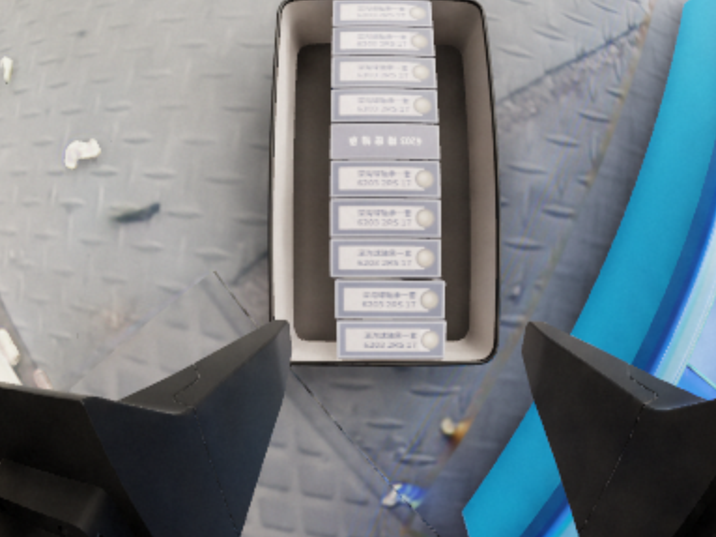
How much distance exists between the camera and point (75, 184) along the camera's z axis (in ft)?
0.721

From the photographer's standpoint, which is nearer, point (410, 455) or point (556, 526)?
point (556, 526)

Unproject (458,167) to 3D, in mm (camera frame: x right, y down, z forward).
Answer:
(53, -54, 211)

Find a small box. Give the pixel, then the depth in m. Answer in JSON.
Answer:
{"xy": [372, 294], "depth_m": 0.167}

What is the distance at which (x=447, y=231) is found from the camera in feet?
0.694

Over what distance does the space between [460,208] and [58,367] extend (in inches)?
10.50

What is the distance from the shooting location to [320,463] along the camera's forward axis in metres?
0.206

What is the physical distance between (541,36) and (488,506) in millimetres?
276

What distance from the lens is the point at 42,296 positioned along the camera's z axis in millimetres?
218

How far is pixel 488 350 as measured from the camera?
171 millimetres

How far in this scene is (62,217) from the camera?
0.720 feet

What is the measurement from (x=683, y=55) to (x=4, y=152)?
47.8 cm

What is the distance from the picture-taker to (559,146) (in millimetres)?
212

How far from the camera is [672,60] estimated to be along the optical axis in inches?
8.21

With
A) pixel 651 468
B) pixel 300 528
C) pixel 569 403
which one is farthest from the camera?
pixel 300 528

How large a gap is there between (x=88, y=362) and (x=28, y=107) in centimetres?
19.1

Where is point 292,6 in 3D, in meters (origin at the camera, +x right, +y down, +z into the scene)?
(-0.031, -0.128, 0.172)
